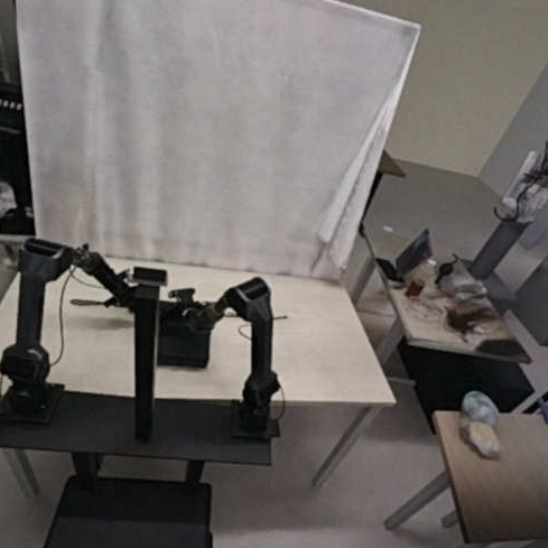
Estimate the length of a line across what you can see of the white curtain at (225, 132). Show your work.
Physical span ≈ 111.8 cm
Edges: (21, 74), (348, 168)
Span in pixels = √((348 − 21)² + (168 − 74)²) = 340 px
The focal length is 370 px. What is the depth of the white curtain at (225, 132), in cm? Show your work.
Depth = focal length × physical span / span in pixels = 370 × 111.8 / 340 = 121.7 cm
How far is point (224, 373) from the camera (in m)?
1.229
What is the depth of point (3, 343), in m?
1.133
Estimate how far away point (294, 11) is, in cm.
107.4
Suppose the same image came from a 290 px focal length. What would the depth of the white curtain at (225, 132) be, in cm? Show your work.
Depth = focal length × physical span / span in pixels = 290 × 111.8 / 340 = 95.4 cm
